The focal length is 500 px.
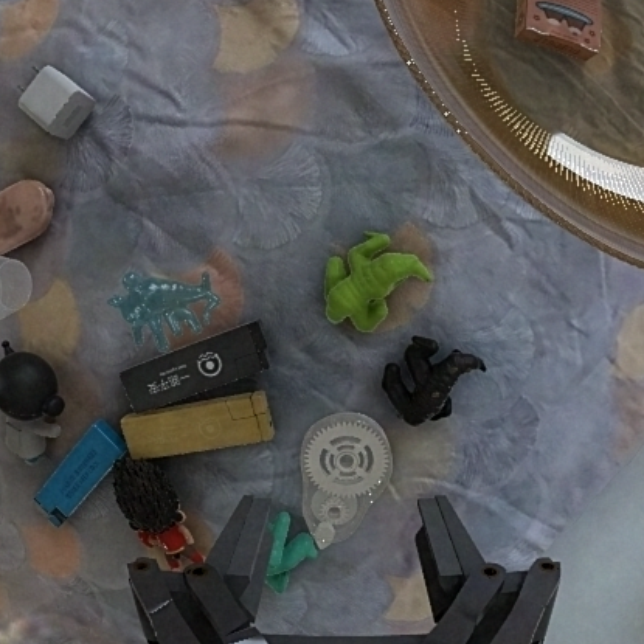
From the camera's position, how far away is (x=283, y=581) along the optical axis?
9.77 inches

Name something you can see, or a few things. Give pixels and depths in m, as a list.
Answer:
- clear correction tape (334, 478): 0.240 m
- black dinosaur toy (418, 360): 0.227 m
- black rectangular box (182, 363): 0.238 m
- white plug charger (61, 101): 0.208 m

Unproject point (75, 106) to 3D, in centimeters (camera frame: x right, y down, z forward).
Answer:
(-12.6, -11.2, 21.7)

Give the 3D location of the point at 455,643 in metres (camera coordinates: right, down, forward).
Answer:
(0.033, 0.079, 0.101)

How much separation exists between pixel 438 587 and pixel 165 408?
16.3 cm

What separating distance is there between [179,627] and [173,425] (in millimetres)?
142

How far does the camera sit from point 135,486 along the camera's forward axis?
233 mm

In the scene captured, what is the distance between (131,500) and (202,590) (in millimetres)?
126

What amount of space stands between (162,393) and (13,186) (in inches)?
5.64

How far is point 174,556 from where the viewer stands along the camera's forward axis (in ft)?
0.814

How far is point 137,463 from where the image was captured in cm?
23.9

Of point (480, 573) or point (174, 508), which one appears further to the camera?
point (174, 508)

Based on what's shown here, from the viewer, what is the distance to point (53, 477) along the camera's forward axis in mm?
250

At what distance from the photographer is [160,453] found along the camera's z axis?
9.63 inches

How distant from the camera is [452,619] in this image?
11.0 cm

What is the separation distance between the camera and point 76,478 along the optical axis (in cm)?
24.9
